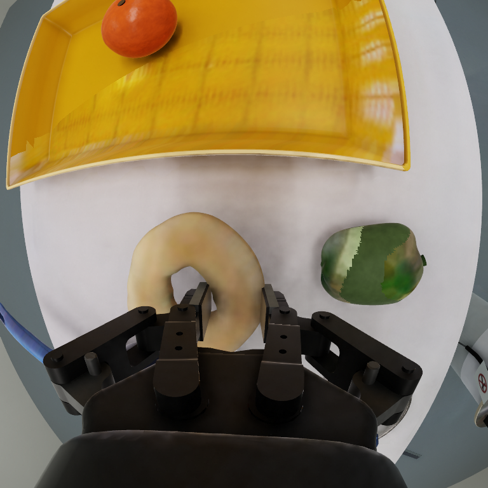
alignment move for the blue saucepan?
left: 247 millimetres, down: 86 millimetres

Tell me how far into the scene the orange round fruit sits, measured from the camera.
around 122 millimetres

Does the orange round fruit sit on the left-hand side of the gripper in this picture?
yes

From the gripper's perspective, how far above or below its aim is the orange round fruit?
up: 216 millimetres

